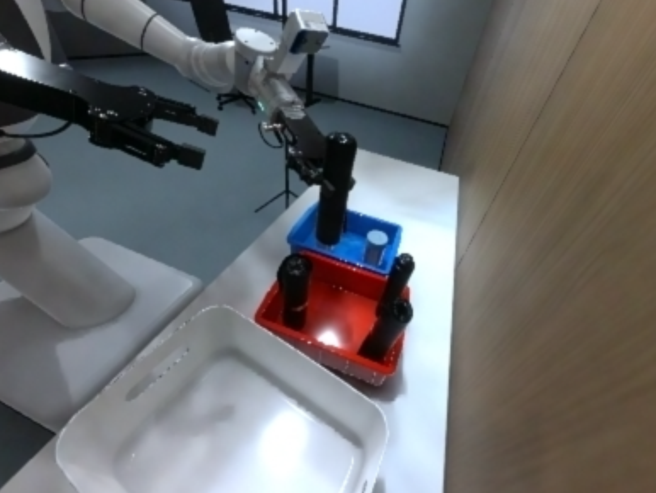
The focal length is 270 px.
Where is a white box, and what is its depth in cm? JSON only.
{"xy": [216, 478], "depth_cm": 33.5}
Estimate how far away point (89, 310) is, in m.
0.786
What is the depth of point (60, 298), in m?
0.758
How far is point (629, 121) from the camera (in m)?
0.241
